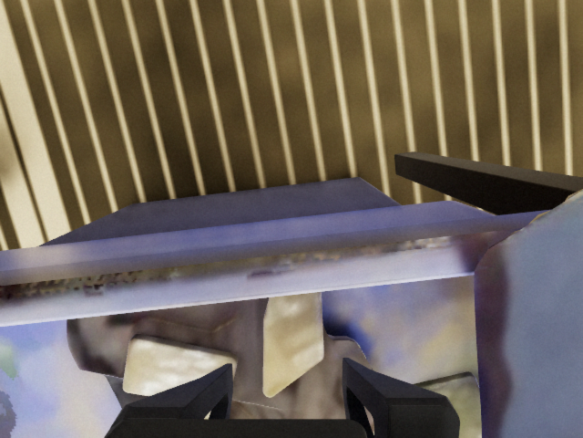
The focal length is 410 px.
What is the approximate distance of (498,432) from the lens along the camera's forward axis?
15.1 centimetres

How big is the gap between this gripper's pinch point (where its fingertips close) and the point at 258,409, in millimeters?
78

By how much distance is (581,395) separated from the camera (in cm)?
13.5

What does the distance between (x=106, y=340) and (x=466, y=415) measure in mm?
223

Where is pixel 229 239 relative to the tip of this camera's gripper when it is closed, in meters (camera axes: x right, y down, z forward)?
(-0.029, -0.062, 0.009)

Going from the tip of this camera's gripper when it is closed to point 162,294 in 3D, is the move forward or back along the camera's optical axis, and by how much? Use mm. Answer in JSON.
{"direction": "back", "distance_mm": 70}

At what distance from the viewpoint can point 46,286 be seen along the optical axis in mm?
123

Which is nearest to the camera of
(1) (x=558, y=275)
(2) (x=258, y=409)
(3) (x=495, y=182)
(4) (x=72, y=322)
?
(1) (x=558, y=275)

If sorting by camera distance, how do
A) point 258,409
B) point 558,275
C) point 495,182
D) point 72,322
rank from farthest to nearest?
point 495,182
point 258,409
point 72,322
point 558,275

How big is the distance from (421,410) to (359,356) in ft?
0.407

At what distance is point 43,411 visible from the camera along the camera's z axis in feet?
0.867

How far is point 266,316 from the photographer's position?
0.225 m

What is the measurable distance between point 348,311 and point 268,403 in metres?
0.072

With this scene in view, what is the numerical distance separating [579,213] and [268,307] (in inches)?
6.00

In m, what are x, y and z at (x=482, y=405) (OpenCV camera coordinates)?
(0.068, 0.066, 0.146)

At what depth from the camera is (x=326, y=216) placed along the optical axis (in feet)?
0.755

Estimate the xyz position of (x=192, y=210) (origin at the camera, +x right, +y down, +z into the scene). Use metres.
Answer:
(-0.114, -0.010, 0.474)

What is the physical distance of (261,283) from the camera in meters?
0.122

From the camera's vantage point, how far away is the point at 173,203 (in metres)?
0.555

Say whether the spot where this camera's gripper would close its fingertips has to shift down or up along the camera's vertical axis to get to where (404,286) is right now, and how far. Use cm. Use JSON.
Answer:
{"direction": "up", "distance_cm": 3.2}

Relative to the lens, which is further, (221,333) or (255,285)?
(221,333)

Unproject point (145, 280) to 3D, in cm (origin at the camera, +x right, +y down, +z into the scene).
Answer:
(-4.3, 1.8, 12.2)

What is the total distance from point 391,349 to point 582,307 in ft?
0.475

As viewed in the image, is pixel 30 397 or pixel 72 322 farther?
pixel 30 397

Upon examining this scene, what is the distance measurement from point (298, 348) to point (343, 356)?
28 mm

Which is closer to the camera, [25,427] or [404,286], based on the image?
[404,286]

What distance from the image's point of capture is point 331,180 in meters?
0.594
